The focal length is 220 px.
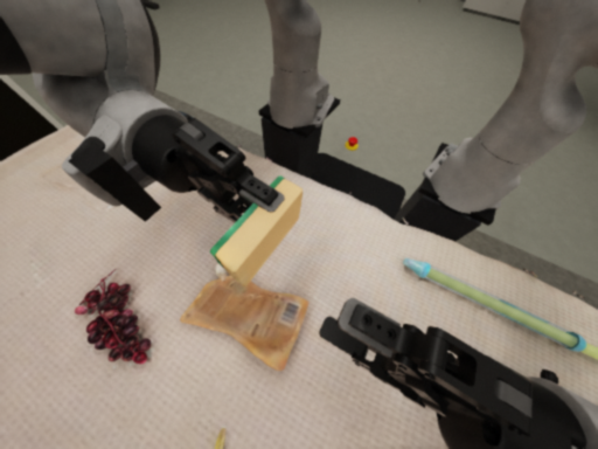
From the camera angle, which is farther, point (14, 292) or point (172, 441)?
point (14, 292)

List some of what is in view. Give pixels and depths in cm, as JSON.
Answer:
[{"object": "brown pouch", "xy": [234, 302], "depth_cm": 37.8}, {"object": "long slim tube", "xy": [523, 318], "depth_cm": 38.7}]

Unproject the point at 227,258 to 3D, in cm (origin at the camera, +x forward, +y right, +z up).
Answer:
(17.5, -5.7, -2.7)

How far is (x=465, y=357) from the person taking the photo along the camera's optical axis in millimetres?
125

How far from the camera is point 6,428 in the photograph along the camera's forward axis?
0.30 meters

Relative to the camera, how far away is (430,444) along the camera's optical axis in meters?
0.32

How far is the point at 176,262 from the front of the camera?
43.0 centimetres

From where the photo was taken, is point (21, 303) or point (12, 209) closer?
point (21, 303)

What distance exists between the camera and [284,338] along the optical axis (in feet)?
1.13

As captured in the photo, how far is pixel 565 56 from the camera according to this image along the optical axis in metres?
0.29

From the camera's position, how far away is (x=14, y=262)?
41.3 centimetres

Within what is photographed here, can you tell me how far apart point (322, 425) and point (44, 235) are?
2.025ft

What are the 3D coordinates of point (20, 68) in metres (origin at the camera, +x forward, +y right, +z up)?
(0.185, -0.233, 0.130)

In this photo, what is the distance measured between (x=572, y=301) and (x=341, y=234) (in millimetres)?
466

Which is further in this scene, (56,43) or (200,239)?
(200,239)

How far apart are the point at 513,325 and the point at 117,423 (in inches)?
26.04

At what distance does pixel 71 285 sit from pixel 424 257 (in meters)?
0.68

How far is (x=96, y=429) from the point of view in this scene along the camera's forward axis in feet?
1.01
